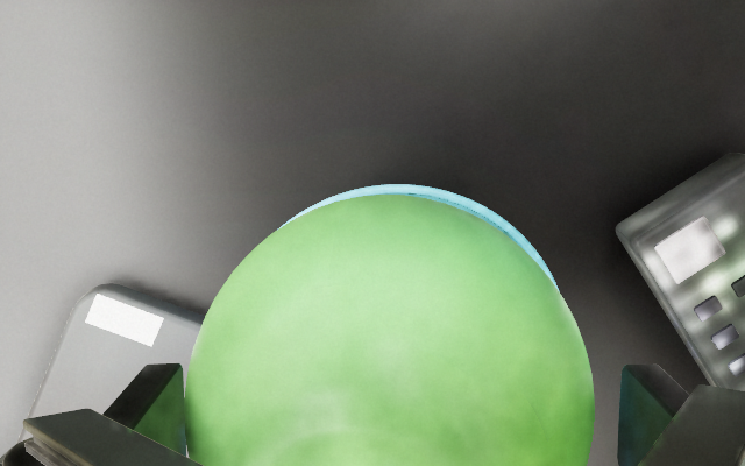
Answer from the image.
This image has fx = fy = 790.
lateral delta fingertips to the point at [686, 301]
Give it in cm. right 8.6 centimeters
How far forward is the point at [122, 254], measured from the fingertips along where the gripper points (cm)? 9.0 centimeters
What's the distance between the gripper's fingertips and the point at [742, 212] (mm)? 123 millimeters
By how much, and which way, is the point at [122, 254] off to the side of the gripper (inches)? left 3.4 inches
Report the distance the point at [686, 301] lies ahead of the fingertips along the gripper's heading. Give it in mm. 66 millimeters
